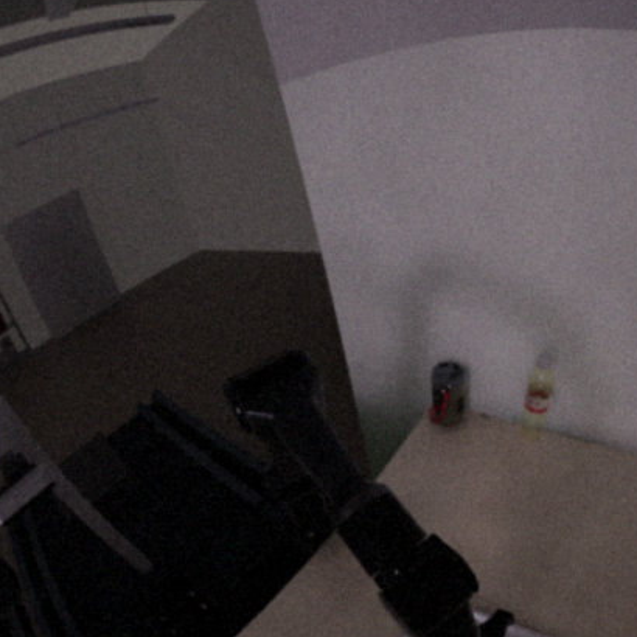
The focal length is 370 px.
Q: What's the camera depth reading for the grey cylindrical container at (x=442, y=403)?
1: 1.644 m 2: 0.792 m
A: 2
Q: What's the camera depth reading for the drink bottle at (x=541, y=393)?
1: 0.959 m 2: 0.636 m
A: 2
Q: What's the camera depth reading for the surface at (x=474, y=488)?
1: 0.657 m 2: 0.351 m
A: 1
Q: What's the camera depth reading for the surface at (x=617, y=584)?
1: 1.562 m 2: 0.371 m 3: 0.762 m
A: 2
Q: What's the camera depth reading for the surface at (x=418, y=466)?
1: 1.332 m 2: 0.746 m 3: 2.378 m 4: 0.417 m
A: 2
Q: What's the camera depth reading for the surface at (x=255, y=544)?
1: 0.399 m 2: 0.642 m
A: 2
